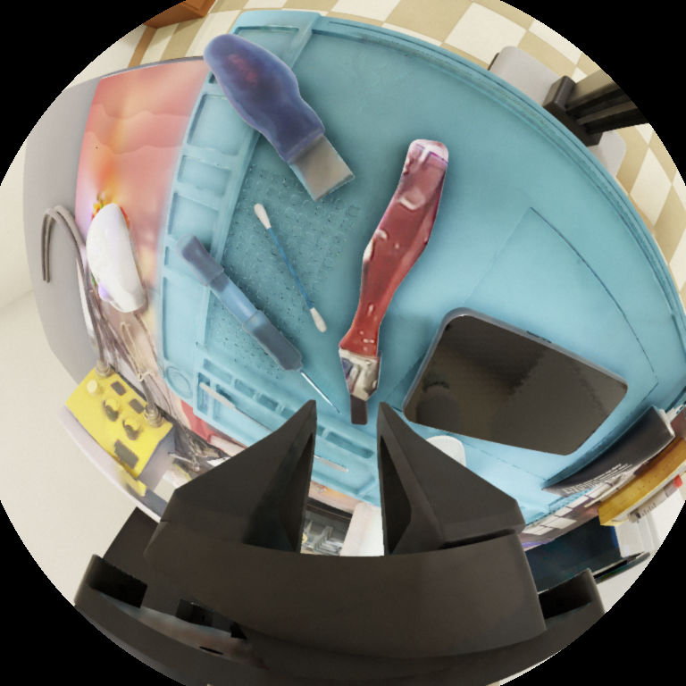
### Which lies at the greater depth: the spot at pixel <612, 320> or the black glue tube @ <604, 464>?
the black glue tube @ <604, 464>

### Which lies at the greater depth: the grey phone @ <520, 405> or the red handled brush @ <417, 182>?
the grey phone

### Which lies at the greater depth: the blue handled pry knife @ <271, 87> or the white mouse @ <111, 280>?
the white mouse

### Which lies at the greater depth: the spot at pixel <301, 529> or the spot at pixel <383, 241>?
the spot at pixel <383, 241>

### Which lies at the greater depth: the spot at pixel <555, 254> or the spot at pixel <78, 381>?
the spot at pixel <78, 381>

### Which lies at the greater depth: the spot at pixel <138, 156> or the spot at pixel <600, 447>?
the spot at pixel <600, 447>

